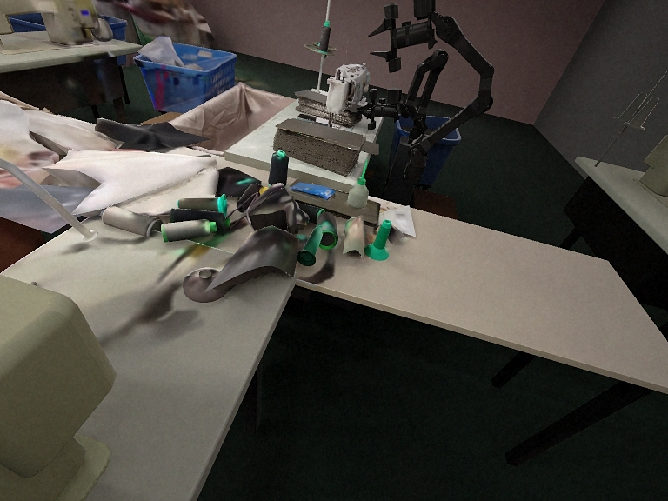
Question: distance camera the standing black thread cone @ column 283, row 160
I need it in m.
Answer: 1.013 meters

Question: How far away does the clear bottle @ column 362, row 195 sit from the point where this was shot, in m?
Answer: 0.994 meters

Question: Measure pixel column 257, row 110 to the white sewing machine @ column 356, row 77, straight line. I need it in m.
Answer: 0.810 meters

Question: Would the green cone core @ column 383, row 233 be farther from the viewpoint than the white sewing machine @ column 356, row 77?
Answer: no

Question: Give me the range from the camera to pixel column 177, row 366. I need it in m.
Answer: 0.526 meters

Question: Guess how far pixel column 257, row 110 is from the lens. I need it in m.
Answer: 2.036 meters

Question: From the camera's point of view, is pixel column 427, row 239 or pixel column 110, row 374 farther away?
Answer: pixel column 427, row 239

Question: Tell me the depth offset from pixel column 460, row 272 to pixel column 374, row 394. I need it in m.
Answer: 0.410 meters

